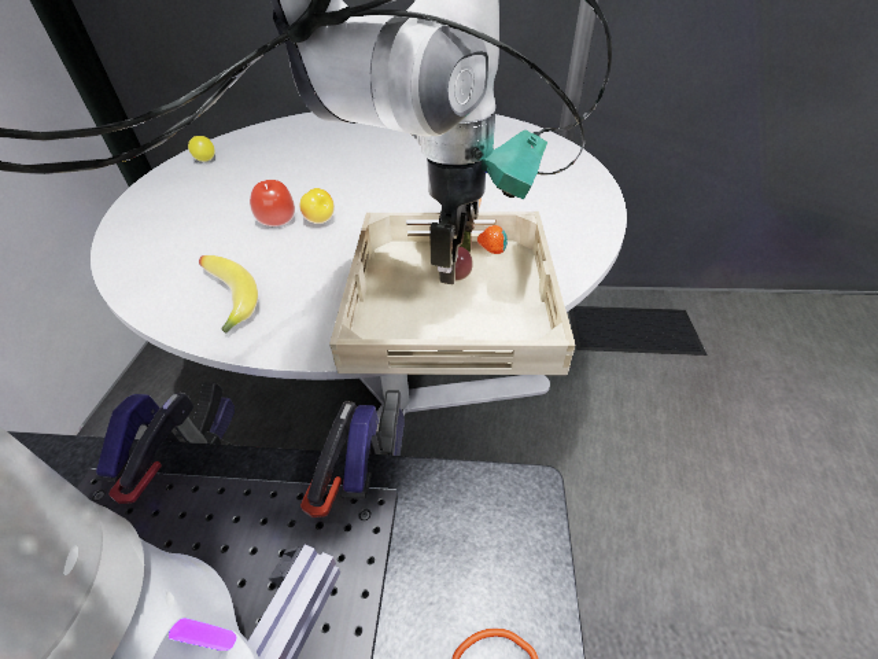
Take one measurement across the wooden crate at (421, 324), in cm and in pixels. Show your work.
Real span ≈ 28.2 cm
Edges: (342, 293), (560, 293)
Apparent span = 560 − 342 = 218 px
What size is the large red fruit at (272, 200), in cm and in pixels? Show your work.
Real span ≈ 7.9 cm
Edges: (272, 180), (272, 226)
Apparent span = 226 − 180 = 46 px
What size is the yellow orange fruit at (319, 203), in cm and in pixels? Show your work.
Real span ≈ 5.9 cm
Edges: (305, 218), (329, 194)
Apparent span = √((329 − 305)² + (218 − 194)²) = 34 px
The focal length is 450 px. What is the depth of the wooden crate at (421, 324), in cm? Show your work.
Depth = focal length × real span / apparent span = 450 × 28.2 / 218 = 58.2 cm
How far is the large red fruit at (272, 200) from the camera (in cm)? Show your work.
Depth = focal length × real span / apparent span = 450 × 7.9 / 46 = 77.3 cm
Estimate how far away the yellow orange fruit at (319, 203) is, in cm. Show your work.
Depth = focal length × real span / apparent span = 450 × 5.9 / 34 = 78.1 cm
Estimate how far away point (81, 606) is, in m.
0.201
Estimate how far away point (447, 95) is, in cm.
39.5
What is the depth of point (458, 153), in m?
0.509
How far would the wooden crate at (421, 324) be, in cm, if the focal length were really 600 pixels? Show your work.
Depth = focal length × real span / apparent span = 600 × 28.2 / 218 = 77.6 cm
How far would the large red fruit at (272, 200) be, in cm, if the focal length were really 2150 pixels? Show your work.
Depth = focal length × real span / apparent span = 2150 × 7.9 / 46 = 369.2 cm
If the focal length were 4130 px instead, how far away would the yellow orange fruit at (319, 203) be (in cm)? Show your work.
Depth = focal length × real span / apparent span = 4130 × 5.9 / 34 = 716.7 cm
